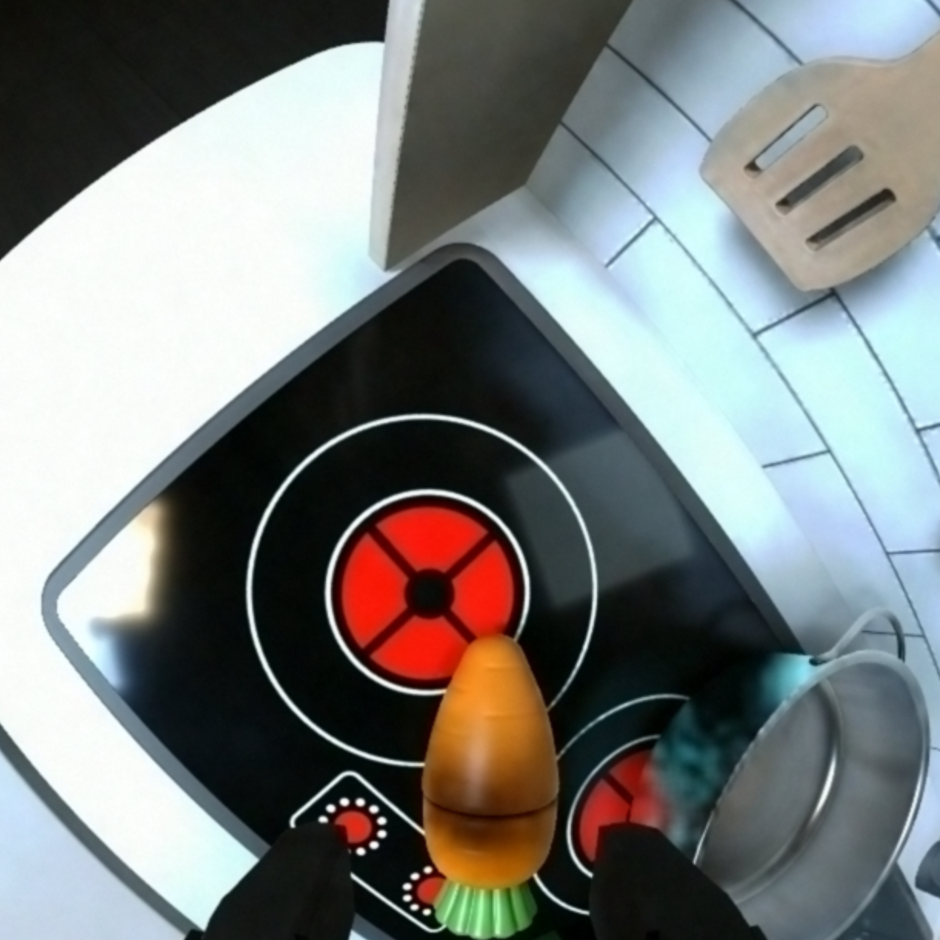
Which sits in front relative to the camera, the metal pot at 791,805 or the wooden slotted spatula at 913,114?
The wooden slotted spatula.
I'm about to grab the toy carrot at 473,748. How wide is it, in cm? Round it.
3 centimetres.
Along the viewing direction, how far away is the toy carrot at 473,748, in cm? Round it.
13 centimetres.
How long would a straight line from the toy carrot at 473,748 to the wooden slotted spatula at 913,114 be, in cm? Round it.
16 centimetres.
